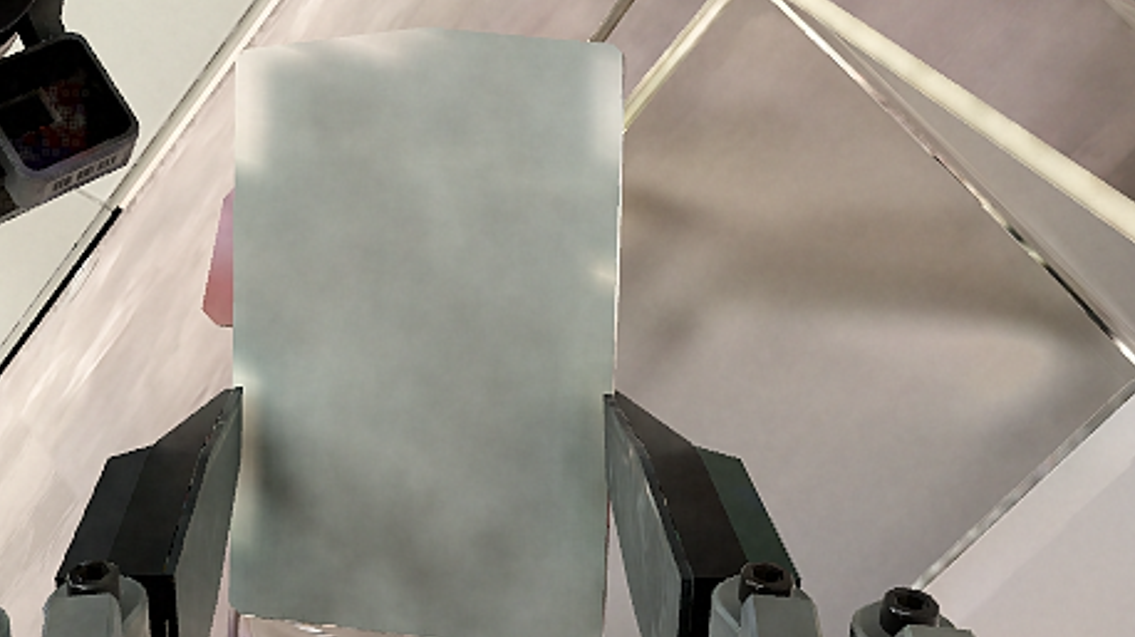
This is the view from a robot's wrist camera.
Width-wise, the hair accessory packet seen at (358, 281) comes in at 5.6 cm.
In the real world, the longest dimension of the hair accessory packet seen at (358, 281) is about 8.9 cm.
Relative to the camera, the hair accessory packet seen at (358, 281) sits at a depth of 19.3 cm.
